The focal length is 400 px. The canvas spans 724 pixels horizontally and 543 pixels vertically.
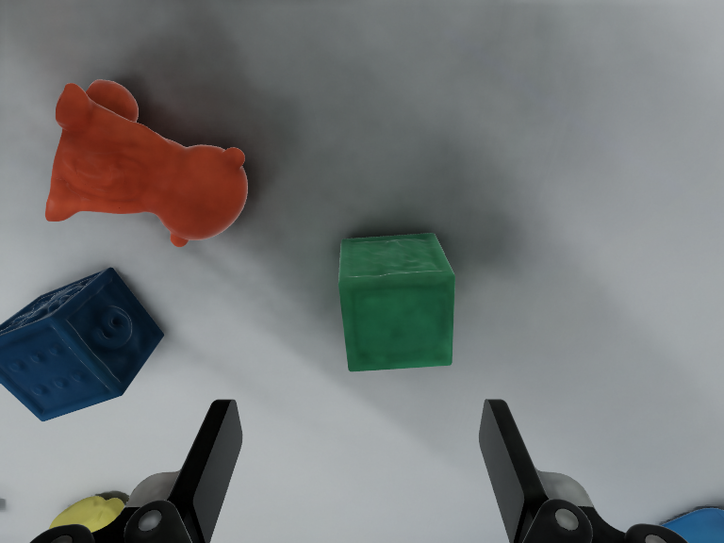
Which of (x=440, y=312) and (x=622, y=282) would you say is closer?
(x=440, y=312)

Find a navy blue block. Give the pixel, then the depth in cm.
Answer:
(91, 314), 21.6 cm

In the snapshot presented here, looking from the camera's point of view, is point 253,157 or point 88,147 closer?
point 88,147

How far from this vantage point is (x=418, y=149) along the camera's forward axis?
0.21 metres

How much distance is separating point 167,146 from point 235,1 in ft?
0.24

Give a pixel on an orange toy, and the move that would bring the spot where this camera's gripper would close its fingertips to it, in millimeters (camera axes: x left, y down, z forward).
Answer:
(191, 200), offset (77, -78, 30)

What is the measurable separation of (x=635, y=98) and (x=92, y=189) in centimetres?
26.1

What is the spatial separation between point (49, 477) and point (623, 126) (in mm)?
469

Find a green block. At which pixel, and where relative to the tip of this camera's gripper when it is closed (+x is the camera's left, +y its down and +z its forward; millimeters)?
(397, 305), offset (-18, -29, 37)

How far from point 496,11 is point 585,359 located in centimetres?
22.2

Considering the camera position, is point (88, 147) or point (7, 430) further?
point (7, 430)

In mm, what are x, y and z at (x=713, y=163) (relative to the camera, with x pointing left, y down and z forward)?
(-189, -58, 217)

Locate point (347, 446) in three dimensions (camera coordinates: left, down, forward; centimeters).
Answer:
(1.1, 13.5, 31.3)

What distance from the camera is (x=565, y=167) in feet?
0.71

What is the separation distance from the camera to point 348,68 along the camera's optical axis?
0.19 metres

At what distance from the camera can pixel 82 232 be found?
23.0 centimetres

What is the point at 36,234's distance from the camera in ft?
0.76

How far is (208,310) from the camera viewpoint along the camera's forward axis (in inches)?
10.04

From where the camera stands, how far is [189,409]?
0.962 ft

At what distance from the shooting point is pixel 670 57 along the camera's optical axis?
19.4 cm
